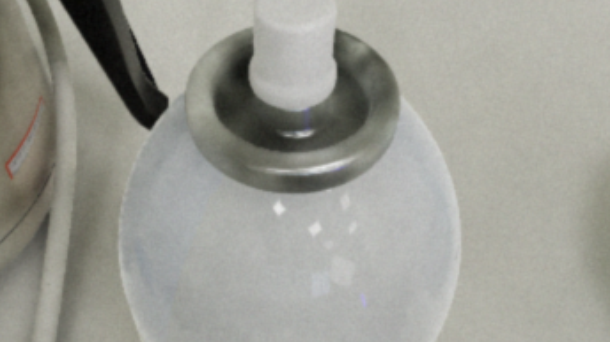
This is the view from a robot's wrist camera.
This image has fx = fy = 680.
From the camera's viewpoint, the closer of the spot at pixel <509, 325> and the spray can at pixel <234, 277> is the spray can at pixel <234, 277>.
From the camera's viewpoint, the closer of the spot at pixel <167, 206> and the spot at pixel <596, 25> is the spot at pixel <167, 206>.
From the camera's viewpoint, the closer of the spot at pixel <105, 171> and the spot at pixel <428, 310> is the spot at pixel <428, 310>.
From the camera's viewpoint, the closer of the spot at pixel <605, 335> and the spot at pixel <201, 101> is the spot at pixel <201, 101>.
